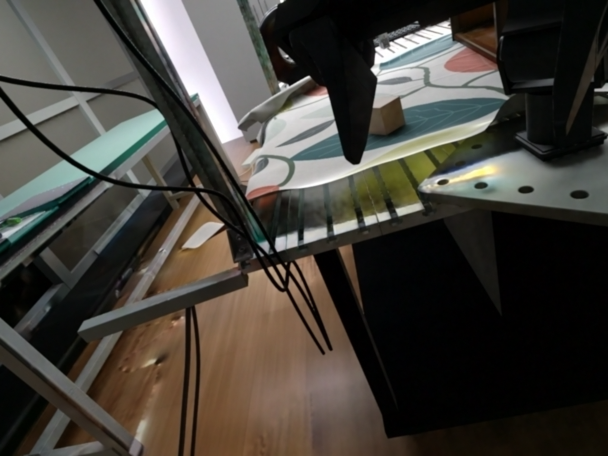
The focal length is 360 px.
The real-world distance between the spot at (x=256, y=313) and the spot at (x=591, y=367) is approximately 43.5in.
The estimated depth of the spot at (x=112, y=402) from the camera is 54.8in.
When the spot at (x=307, y=220) and the spot at (x=256, y=313) are compared by camera distance, the farther is the spot at (x=256, y=313).
The 3D distance between the spot at (x=296, y=57) and the spot at (x=307, y=220) comes to 11.3in.
In camera coordinates, the spot at (x=296, y=57) has a depth of 9.0in.
